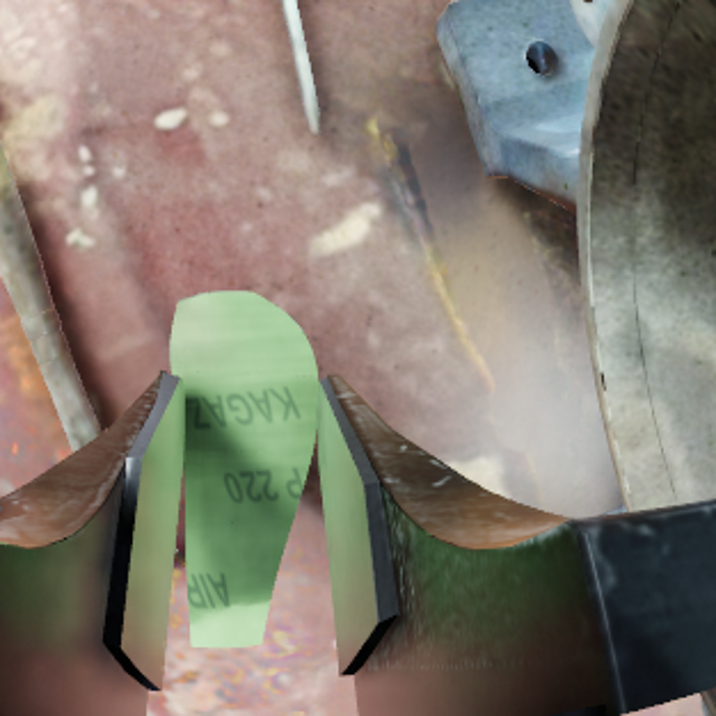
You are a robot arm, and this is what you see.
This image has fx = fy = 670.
Operator: Figure out whether the point at (69, 559) or the brush near (21, 257) is nearer the camera.
Robot: the point at (69, 559)
Operator: Figure out whether the point at (623, 415) or the point at (191, 122) is nearer the camera.
Robot: the point at (623, 415)
Operator: Figure out whether the point at (399, 600) or the point at (26, 56) is nearer the camera.
Robot: the point at (399, 600)
Operator: Depth to the point at (305, 154), please. (in inches)
Robot: 7.2 inches
Operator: Please determine how far apart the point at (69, 559) and the brush near (21, 257) are. (in inches)
Robot: 5.0 inches
Operator: Between the point at (305, 154) and the point at (191, 122), what's the distance in inches?
Robot: 1.3 inches
Operator: In this photo, does the point at (14, 371) lie less than 3 inches from the point the shot was taken from?
Robot: no
Operator: Could you work out the distance between the point at (14, 371) and the point at (399, 600) in inches?
Robot: 5.7 inches
